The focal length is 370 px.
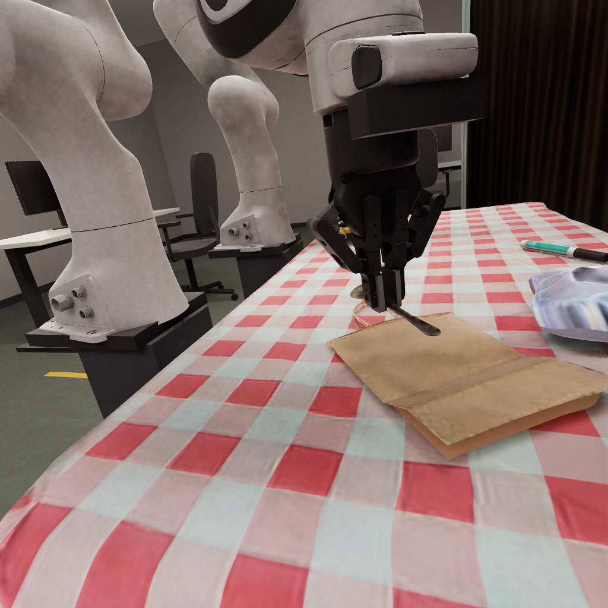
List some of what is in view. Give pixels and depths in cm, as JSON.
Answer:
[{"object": "teal marker", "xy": [549, 247], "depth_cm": 61.8}, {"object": "dark spoon", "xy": [423, 327], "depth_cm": 30.6}, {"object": "brown paper bag", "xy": [468, 403], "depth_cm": 26.9}]

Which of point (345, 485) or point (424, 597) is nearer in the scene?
point (424, 597)

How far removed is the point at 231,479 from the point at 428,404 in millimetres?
149

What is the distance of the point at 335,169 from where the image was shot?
0.302 metres

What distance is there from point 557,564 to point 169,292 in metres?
0.503

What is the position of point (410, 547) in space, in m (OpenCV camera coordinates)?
(0.055, 0.125, 0.193)

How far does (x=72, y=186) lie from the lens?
18.05 inches

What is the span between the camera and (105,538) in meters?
0.223

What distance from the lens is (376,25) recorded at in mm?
246

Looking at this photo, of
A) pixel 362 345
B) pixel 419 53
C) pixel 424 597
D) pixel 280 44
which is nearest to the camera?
pixel 424 597

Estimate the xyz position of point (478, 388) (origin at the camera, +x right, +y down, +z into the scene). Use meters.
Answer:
(0.132, 0.064, 0.284)

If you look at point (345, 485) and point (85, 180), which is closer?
point (345, 485)

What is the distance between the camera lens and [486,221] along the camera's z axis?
3.117 ft

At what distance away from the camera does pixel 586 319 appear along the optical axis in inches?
12.97

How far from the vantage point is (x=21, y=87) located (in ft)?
1.247

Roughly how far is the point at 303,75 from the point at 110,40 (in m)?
0.266

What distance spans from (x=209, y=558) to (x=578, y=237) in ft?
2.578

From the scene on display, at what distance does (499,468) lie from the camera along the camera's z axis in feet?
0.761
